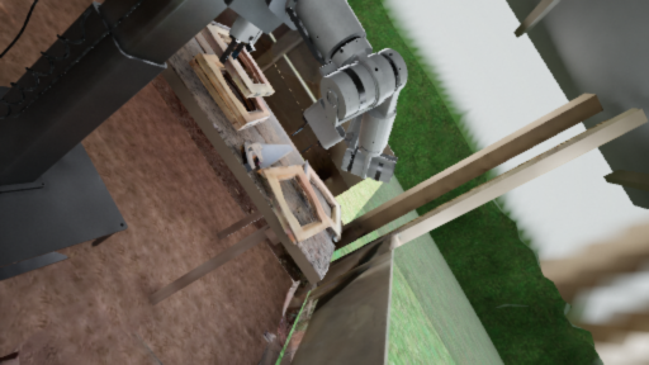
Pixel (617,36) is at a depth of 164.5 cm.
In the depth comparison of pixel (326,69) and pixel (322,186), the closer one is pixel (326,69).
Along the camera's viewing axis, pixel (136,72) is 78.1 cm out.
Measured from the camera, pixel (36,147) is 83.9 cm away.
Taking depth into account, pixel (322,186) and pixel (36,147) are 111.9 cm apart.
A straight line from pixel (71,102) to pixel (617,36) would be 226.6 cm long.
